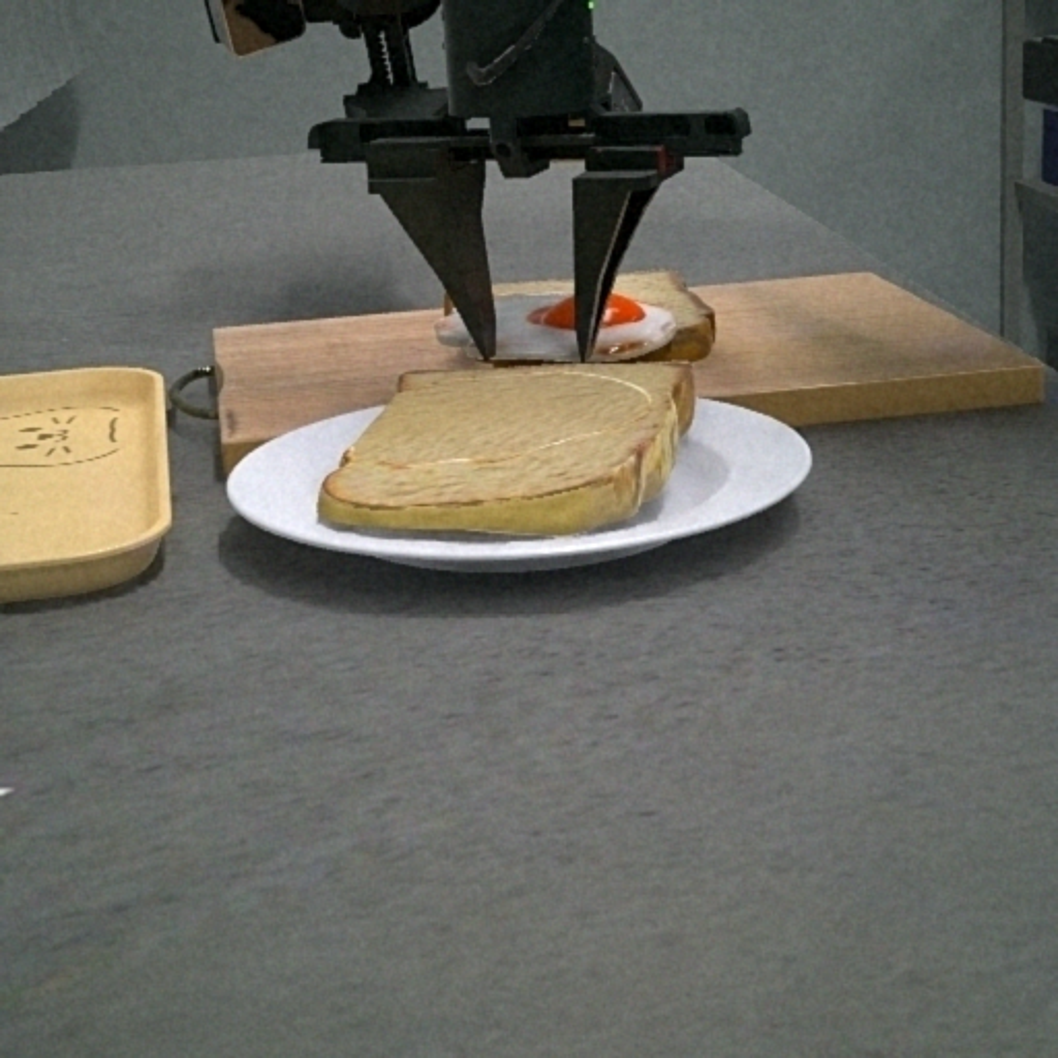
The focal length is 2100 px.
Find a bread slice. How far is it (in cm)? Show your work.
Location: (527, 474)
Edge pixels: (343, 455), (677, 447)
Size in the image = √((677 - 343)² + (455 - 447)²) = 334 px
Physical size ≈ 11.5 cm
Depth = focal length · physical size / size in the image = 2100 · 11.5 / 334 = 72.3 cm
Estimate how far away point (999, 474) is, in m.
0.763
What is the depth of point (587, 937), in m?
0.445
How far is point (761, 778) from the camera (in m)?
0.519
